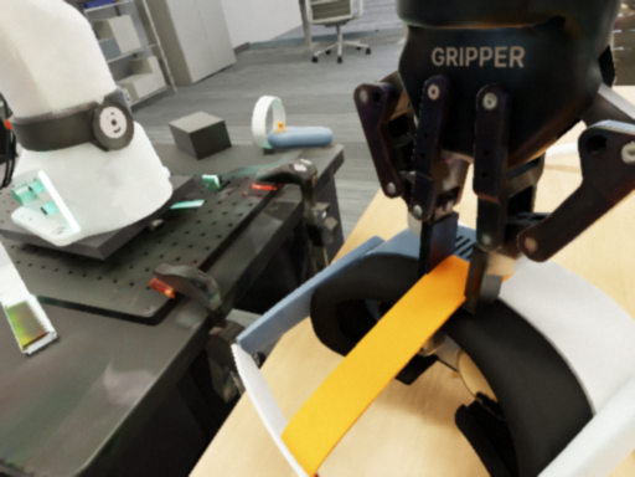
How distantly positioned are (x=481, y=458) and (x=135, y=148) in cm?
47.2

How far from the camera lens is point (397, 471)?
0.26 metres

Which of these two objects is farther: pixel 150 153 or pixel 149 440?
pixel 149 440

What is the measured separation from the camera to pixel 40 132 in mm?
429

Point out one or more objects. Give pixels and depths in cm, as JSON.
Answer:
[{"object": "dark box", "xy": [212, 132], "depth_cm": 76.3}, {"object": "hand controller", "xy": [299, 137], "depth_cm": 71.6}]

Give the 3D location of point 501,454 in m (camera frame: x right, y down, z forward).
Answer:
(0.098, 0.115, 0.219)

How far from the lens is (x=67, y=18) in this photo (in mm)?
407

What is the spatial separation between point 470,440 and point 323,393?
0.10m

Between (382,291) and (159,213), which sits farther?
(159,213)

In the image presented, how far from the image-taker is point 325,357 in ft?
1.13

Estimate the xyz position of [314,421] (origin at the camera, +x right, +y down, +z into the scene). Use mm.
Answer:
(-1, 84, 187)

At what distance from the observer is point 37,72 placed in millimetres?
403

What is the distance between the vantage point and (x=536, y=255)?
15.8cm

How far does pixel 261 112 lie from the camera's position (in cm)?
69.5

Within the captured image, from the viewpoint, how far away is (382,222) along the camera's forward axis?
49.6cm

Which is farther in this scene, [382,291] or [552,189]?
[552,189]

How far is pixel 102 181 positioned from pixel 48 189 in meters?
0.05

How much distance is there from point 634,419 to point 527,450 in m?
0.05
